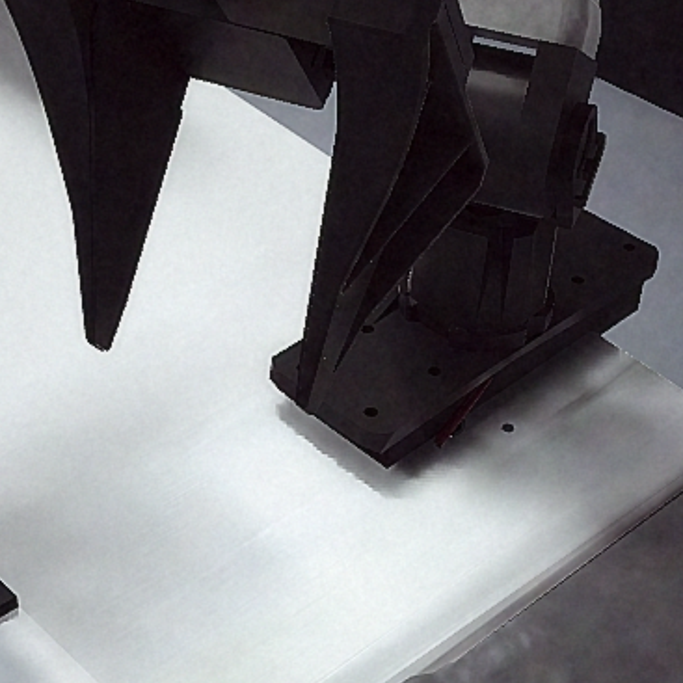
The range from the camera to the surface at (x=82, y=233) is 41.8 cm.
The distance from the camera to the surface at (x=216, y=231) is 82.5 cm.
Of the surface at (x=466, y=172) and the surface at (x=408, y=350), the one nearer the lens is the surface at (x=466, y=172).
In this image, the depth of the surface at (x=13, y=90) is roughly 91.1 cm.
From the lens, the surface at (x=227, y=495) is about 68.4 cm away.
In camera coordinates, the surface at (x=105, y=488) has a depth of 68.2 cm.
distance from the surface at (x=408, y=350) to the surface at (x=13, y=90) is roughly 31.1 cm
